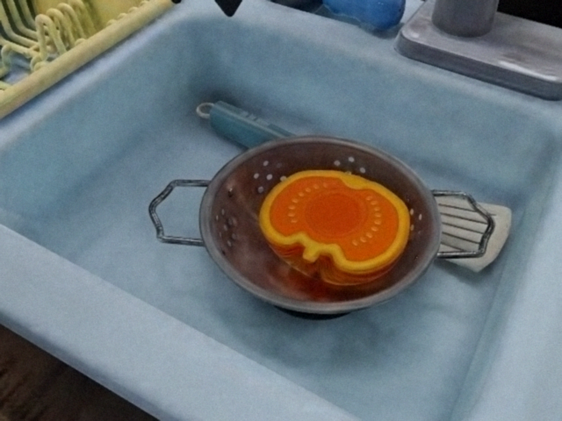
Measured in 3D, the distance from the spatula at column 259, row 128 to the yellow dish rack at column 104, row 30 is 3.6 in.
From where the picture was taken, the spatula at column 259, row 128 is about 12.3 in away.
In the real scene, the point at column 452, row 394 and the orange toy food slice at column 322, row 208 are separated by 3.5 in, point to point.
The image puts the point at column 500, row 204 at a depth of 11.9 in.
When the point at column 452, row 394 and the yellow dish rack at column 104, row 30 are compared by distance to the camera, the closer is the point at column 452, row 394.
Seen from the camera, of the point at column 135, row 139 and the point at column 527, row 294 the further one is the point at column 135, row 139.
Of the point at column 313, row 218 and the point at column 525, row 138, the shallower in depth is the point at column 313, row 218.
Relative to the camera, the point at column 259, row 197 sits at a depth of 10.8 in.
